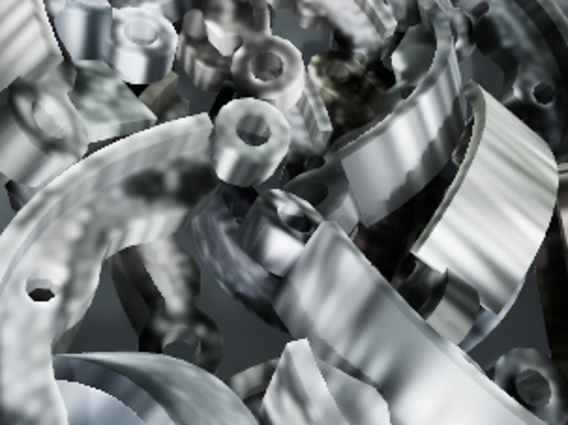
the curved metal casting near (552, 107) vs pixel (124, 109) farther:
curved metal casting near (552, 107)
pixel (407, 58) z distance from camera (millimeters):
159
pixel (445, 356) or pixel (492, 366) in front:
pixel (445, 356)
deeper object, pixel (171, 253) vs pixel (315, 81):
pixel (315, 81)
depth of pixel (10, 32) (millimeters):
100
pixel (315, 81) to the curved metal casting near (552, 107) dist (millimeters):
60
